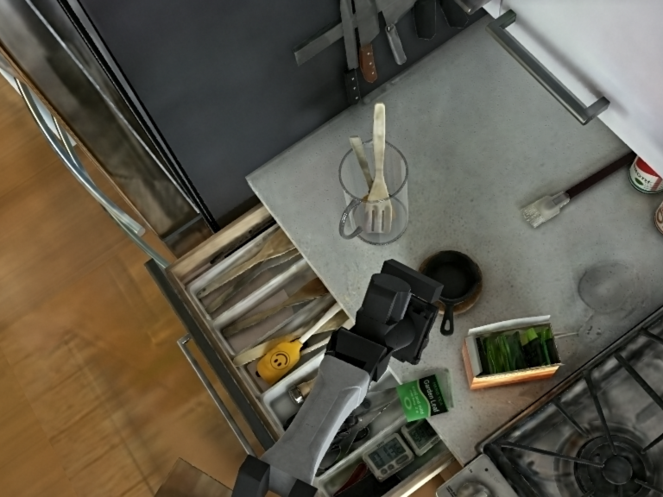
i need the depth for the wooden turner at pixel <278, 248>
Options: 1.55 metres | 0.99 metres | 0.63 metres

1.55 metres

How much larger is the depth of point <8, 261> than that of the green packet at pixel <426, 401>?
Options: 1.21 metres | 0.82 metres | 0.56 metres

1.21 metres

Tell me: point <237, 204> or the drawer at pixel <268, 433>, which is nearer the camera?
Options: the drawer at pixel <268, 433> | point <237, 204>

the drawer at pixel <268, 433>

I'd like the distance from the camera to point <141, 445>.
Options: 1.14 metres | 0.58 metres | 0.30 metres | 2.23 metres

2.23 metres

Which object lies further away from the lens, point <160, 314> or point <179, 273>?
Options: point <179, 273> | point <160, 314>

point <160, 314>

